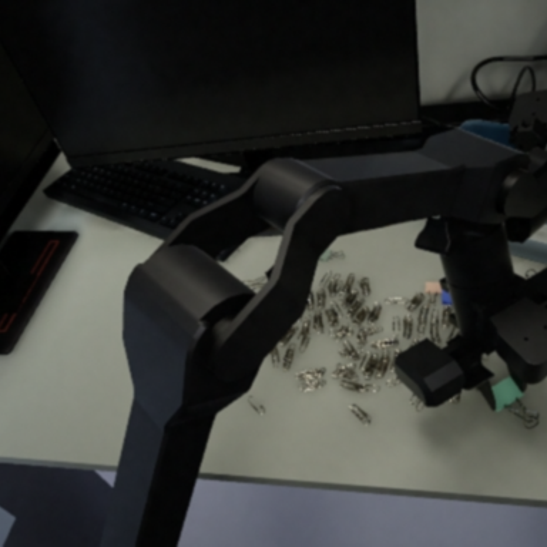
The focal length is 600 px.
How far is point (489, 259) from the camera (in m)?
0.49
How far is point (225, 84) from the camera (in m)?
0.71
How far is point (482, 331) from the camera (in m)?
0.51
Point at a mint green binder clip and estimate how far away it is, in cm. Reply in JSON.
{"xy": [500, 389], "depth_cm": 59.8}
